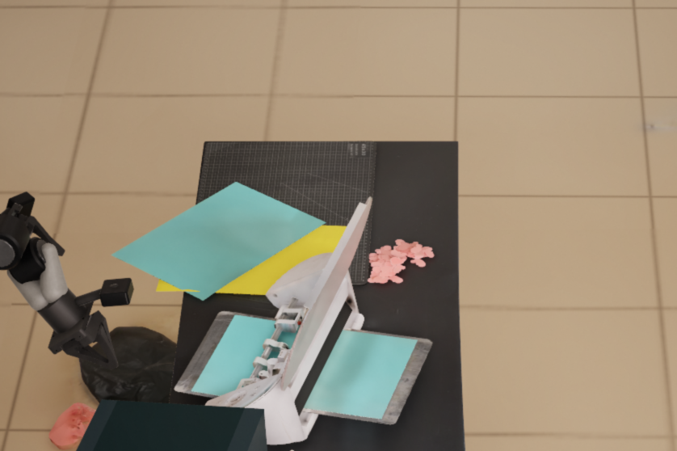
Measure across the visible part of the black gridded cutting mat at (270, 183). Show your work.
True size ≈ 29.8 cm
Edge pixels: (200, 183), (374, 183)
Apparent size = 374 - 200 = 174 px
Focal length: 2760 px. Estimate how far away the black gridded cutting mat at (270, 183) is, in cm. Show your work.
Depth = focal length * true size / apparent size = 2760 * 29.8 / 174 = 472.7 cm
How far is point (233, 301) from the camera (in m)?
4.428
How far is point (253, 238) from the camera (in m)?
4.573
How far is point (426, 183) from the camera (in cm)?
471.2
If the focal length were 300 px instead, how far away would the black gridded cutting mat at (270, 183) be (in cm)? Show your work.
Depth = focal length * true size / apparent size = 300 * 29.8 / 174 = 51.4 cm
